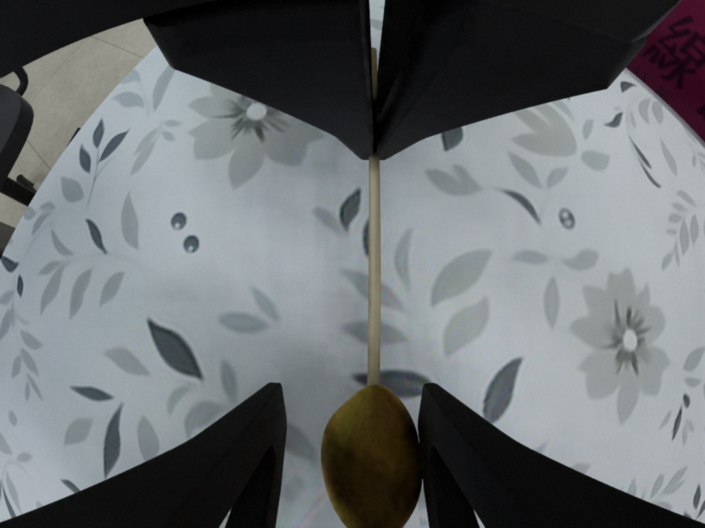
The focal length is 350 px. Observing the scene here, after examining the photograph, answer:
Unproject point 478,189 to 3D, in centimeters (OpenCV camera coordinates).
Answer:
(5.9, -3.5, 15.3)

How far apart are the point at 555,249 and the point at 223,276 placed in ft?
0.501

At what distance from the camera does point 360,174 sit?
15.4 cm

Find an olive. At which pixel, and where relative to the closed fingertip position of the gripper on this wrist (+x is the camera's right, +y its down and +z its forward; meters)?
(375, 419), offset (0.005, -0.001, -0.010)

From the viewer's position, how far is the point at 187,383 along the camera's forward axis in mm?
134

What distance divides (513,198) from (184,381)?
172 millimetres

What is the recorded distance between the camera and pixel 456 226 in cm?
14.9

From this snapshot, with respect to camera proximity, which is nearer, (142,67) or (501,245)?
(501,245)

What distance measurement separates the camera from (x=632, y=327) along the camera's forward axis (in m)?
0.138

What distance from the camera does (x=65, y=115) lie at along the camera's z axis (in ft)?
3.469

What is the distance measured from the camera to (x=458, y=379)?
13.5 centimetres

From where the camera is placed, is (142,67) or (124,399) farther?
(142,67)

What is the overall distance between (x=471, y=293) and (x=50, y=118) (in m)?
1.811

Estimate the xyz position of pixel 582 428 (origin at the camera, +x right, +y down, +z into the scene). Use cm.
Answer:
(10.9, 7.8, 12.8)

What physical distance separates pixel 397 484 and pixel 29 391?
0.208 metres

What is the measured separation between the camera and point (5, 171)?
20.25 inches

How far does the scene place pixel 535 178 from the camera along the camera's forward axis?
15.4 centimetres
